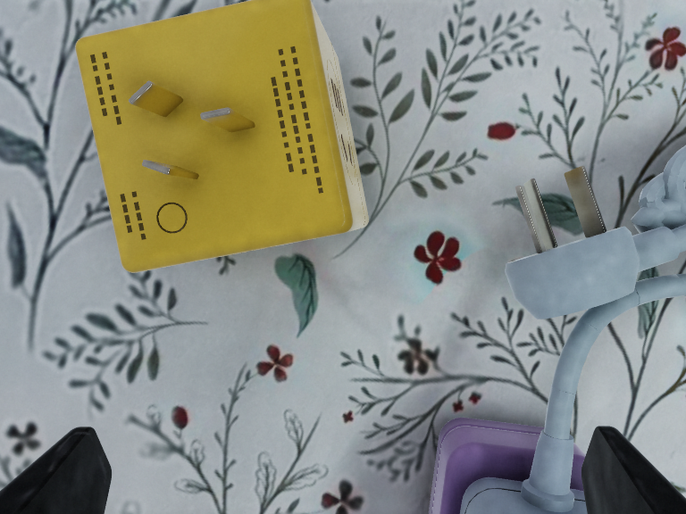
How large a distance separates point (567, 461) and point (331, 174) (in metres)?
0.101

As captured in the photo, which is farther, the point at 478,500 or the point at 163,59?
the point at 478,500

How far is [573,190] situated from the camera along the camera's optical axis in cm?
16.7

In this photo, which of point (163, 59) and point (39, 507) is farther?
point (163, 59)

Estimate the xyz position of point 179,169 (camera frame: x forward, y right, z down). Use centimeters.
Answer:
(14.1, -3.6, -1.9)

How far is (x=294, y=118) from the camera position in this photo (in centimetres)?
14.8

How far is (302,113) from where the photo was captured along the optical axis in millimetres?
148

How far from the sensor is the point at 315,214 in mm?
150

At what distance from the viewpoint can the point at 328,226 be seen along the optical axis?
149 mm

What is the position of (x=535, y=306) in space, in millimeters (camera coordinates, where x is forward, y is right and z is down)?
(162, 51, 13)

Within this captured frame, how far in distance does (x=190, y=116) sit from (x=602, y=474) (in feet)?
0.384

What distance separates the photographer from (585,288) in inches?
5.99

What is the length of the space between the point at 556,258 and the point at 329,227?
57 millimetres

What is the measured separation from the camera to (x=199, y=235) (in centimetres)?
15.3

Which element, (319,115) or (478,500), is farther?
(478,500)

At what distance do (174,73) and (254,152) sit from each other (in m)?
0.027

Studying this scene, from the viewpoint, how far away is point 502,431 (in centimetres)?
20.3
